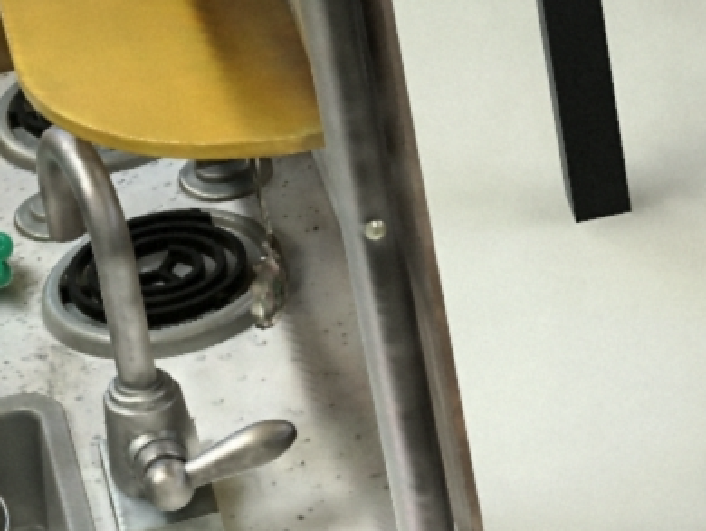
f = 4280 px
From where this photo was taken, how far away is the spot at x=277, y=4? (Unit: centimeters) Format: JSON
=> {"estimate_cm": 204}
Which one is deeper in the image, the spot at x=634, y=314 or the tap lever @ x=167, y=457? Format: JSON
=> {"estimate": "spot at x=634, y=314"}
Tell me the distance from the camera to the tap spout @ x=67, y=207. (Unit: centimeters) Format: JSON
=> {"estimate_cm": 212}
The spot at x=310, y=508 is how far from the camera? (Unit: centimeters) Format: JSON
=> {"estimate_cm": 212}
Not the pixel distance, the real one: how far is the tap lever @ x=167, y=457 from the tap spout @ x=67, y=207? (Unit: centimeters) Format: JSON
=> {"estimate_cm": 14}
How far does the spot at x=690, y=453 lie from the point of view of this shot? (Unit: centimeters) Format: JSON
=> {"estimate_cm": 309}
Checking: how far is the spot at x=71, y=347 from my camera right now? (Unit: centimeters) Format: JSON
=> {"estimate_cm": 227}
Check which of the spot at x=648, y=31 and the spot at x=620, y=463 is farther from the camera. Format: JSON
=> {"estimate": "spot at x=648, y=31"}
